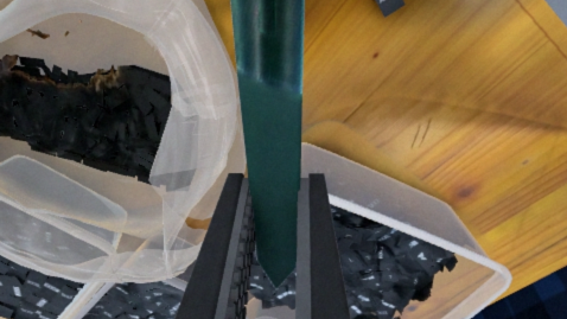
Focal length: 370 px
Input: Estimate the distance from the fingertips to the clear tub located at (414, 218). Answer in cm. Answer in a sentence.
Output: From the fingertips, the distance to the clear tub located at (414, 218) comes to 15.6 centimetres.
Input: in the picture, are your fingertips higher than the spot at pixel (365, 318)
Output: Yes.
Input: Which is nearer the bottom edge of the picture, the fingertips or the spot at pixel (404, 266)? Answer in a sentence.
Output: The spot at pixel (404, 266) is closer to the bottom edge than the fingertips.
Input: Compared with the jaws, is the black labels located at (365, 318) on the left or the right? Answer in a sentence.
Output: Relative to the gripper, the black labels located at (365, 318) are on the right.
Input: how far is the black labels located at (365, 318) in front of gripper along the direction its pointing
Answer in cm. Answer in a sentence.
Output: The approach-axis offset between the TCP and the black labels located at (365, 318) is 10.6 centimetres.
